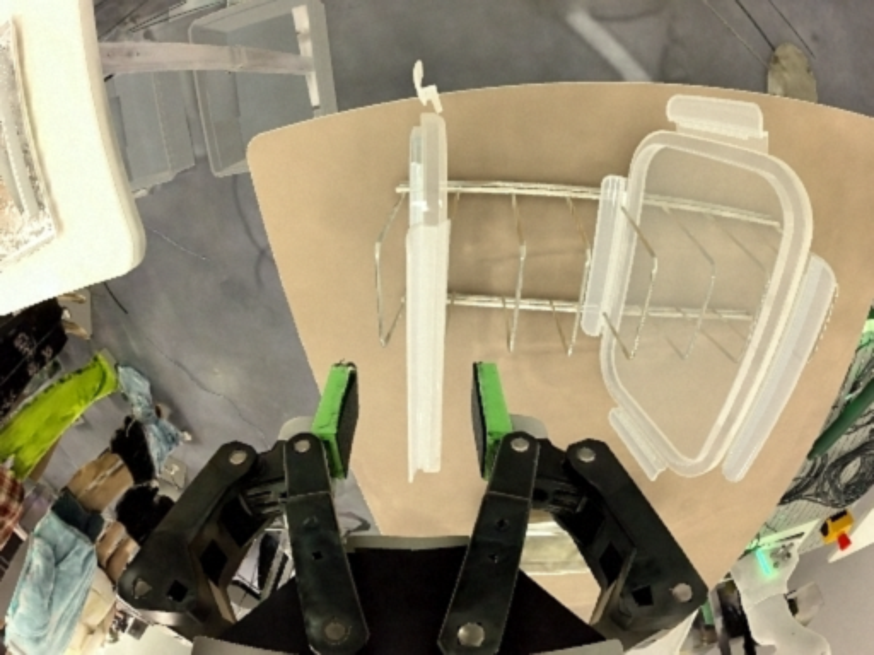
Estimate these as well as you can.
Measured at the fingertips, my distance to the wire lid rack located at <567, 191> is 7.0 inches.
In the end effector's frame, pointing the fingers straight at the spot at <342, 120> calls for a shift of 2.1 inches left and 3.6 inches up.
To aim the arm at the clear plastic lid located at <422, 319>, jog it 0.1 inches right and 0.9 inches up.
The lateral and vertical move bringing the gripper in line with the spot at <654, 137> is 5.5 inches right and 3.6 inches up.
